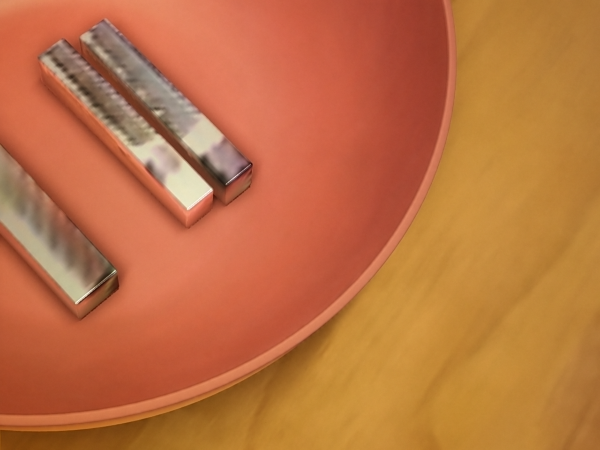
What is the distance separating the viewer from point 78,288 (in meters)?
0.275

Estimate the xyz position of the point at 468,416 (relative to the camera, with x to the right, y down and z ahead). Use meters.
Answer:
(0.041, 0.047, 0.288)

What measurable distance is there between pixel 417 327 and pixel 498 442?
0.034 metres

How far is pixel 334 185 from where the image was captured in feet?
0.947

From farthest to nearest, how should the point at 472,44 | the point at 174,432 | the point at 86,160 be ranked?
1. the point at 472,44
2. the point at 86,160
3. the point at 174,432

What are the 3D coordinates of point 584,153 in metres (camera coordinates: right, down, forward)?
(0.077, -0.019, 0.320)

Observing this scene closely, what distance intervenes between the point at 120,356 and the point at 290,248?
4.8 centimetres

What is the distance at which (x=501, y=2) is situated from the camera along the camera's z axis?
337mm

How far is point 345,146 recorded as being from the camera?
291 mm

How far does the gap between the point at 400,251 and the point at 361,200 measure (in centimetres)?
3.3

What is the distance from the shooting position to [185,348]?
10.79 inches

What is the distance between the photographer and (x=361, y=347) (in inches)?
11.50

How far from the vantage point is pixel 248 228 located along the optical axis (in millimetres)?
296

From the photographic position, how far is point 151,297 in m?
0.288

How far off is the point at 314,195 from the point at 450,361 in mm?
53

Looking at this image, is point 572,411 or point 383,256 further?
point 572,411

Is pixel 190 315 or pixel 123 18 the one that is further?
pixel 123 18

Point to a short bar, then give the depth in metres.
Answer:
[176, 191], 0.287 metres
